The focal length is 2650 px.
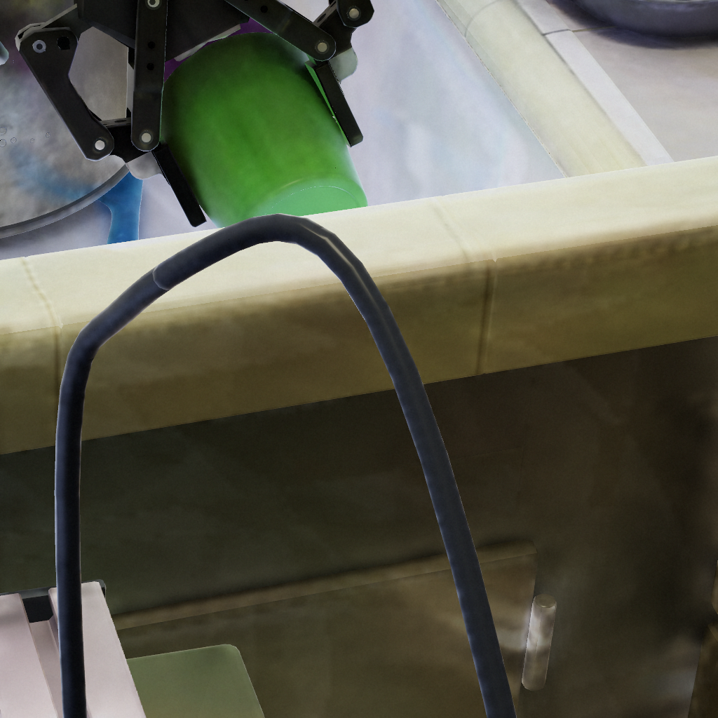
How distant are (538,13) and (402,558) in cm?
24.4

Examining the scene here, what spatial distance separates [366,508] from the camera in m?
1.025

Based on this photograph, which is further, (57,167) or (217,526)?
(57,167)

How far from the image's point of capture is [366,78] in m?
1.221

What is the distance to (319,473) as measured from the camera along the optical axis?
1005mm

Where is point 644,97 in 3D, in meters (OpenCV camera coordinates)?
(0.116, -0.106, 1.076)

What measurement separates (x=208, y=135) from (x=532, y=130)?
133mm

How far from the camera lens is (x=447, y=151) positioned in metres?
1.133

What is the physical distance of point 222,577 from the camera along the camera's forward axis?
3.351ft

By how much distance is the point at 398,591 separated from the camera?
1.045 meters

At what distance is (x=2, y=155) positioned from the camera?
48.37 inches

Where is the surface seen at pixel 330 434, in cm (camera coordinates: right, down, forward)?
(-1.1, 2.8, 99.5)

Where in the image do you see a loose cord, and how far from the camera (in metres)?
(73,387), 0.533 metres

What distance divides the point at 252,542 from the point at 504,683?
22.19 inches

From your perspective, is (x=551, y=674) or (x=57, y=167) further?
(x=57, y=167)

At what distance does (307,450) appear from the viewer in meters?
0.996

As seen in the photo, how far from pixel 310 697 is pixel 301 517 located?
0.090 meters

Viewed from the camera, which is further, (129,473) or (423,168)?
(423,168)
